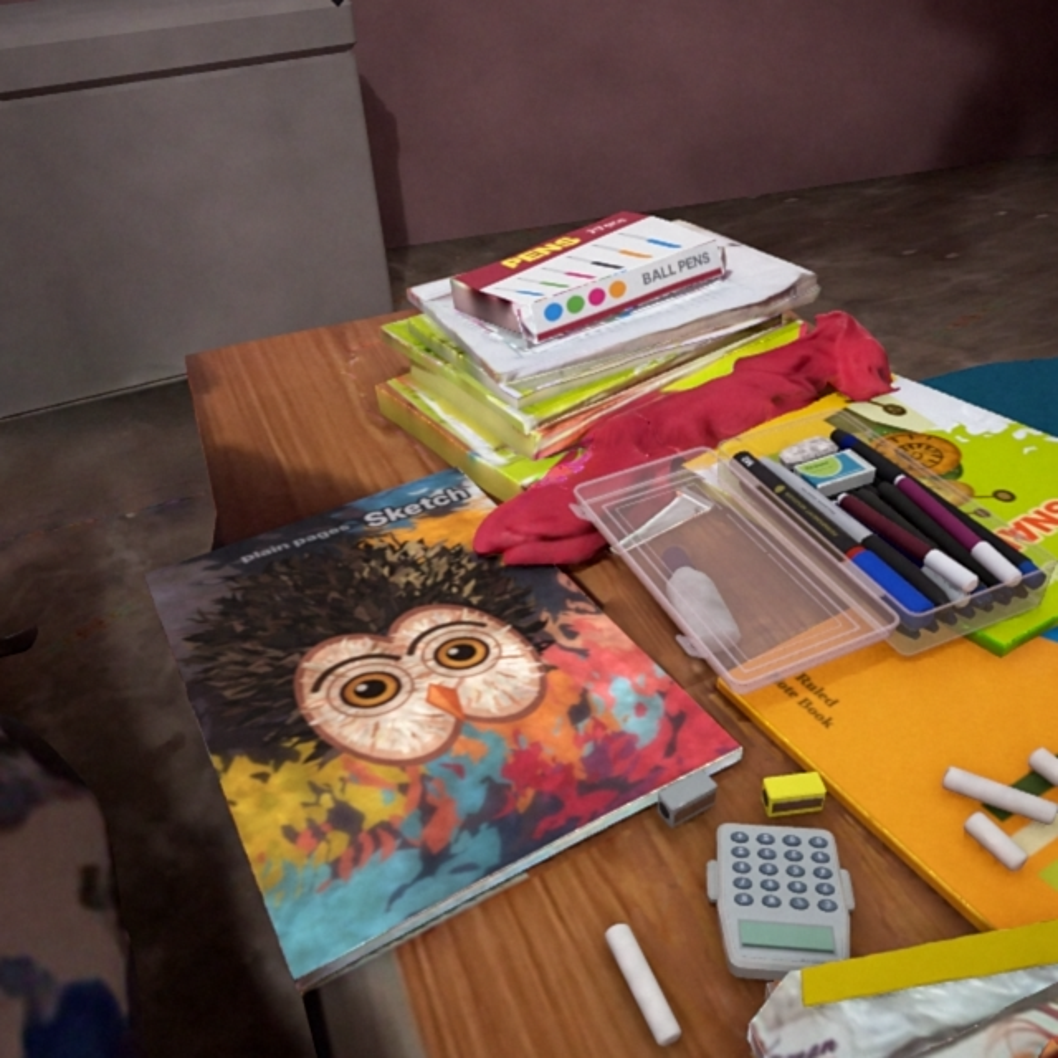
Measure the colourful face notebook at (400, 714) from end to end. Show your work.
Actual span ≈ 19.0 cm
Opposite edges: (220, 782), (622, 632)
Span in the image = √((622 − 220)² + (782 − 632)²) = 429 px
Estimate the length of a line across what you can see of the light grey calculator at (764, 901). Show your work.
Actual span ≈ 5.0 cm
Opposite edges: (710, 901), (854, 901)
Span in the image = 854 − 710 = 144 px
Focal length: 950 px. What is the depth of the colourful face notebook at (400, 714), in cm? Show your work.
Depth = focal length × actual span / span in the image = 950 × 19.0 / 429 = 42.1 cm
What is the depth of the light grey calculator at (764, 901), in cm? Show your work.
Depth = focal length × actual span / span in the image = 950 × 5.0 / 144 = 33.0 cm
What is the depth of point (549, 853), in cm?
36.3
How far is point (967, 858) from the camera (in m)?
0.345
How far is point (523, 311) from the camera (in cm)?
55.8
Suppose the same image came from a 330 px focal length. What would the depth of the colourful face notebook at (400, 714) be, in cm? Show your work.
Depth = focal length × actual span / span in the image = 330 × 19.0 / 429 = 14.6 cm
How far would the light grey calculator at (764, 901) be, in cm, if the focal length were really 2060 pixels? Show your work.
Depth = focal length × actual span / span in the image = 2060 × 5.0 / 144 = 71.5 cm
